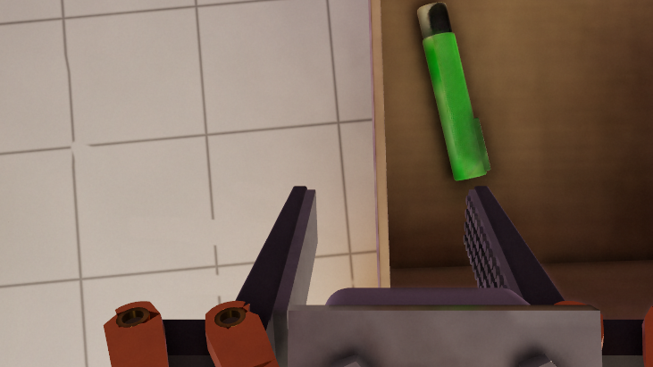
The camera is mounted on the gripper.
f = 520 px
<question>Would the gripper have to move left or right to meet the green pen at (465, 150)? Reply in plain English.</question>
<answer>Hmm, right.</answer>
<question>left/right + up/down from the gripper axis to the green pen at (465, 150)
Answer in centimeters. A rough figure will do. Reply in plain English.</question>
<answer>Shift 5 cm to the right and 3 cm down.</answer>
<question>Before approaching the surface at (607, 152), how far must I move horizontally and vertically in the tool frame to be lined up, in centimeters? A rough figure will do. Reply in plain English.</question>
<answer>To center the surface at (607, 152) on the tool axis, the gripper moves 15 cm to the right and 4 cm down.</answer>
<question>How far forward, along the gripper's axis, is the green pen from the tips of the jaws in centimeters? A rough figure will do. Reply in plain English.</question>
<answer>14 cm or so.</answer>
